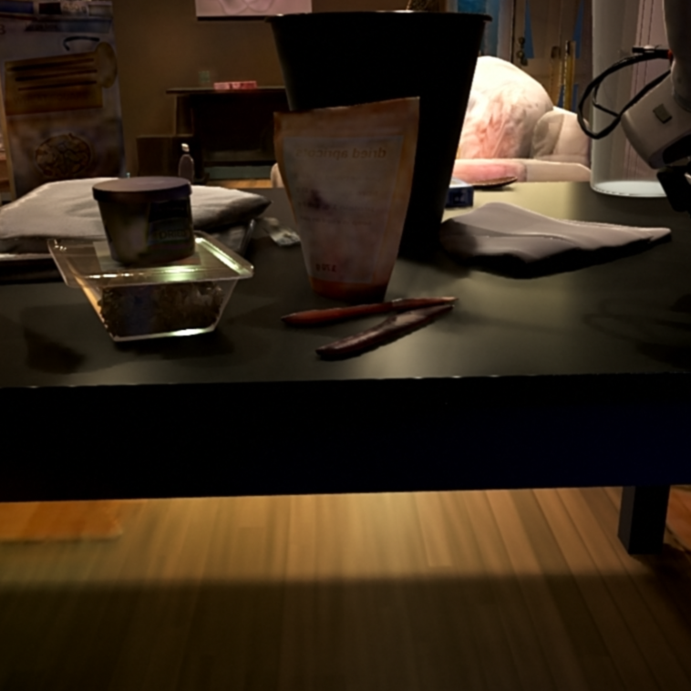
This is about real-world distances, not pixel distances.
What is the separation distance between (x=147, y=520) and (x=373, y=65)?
1.266 meters

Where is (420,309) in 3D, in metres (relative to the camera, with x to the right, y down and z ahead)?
(0.072, -0.034, 0.796)

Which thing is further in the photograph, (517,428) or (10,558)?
(10,558)

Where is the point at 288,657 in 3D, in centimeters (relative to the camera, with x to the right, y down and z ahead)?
(-9.9, 54.1, 144.9)

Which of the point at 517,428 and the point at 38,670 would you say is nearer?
the point at 517,428

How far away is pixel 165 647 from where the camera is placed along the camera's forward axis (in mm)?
1478

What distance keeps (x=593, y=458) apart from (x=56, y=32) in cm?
101.0

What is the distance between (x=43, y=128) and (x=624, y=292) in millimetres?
892

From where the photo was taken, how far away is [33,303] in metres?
0.850

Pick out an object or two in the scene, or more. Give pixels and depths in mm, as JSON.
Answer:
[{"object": "orange-red strip", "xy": [319, 317], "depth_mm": 767}, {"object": "clear plastic food container", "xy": [85, 255], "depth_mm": 774}, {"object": "tub", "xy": [119, 190], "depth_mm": 710}, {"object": "long curved strip", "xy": [386, 329], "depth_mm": 730}, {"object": "upright snack packet", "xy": [371, 183], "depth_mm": 803}, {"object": "light gray cloth", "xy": [470, 238], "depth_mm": 1017}]

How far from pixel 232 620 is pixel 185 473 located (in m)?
0.953

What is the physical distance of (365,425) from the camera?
2.215ft

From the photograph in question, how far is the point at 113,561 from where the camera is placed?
173.2 centimetres

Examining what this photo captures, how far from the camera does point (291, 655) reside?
57.20 inches

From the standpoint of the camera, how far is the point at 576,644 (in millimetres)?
1469

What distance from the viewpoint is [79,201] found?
1.037 metres

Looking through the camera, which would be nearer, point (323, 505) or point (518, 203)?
point (518, 203)

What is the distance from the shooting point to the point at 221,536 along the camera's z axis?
1.813 m
